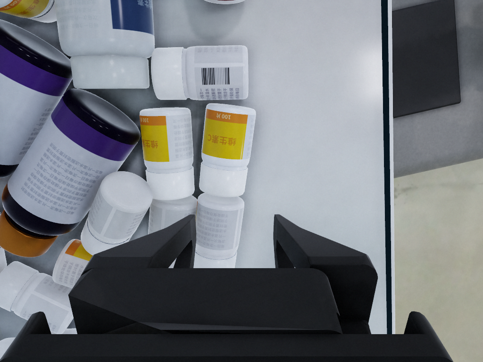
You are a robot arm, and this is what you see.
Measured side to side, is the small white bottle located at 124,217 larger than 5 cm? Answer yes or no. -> no
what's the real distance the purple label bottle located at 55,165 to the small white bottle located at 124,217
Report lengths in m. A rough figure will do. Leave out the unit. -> 0.05
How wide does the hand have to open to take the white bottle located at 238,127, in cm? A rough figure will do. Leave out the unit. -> 3
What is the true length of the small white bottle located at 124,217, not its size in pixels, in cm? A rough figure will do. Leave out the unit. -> 4
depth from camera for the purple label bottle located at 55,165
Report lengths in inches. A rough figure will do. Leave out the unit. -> 8
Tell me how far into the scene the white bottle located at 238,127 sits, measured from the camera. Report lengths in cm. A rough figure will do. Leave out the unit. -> 21
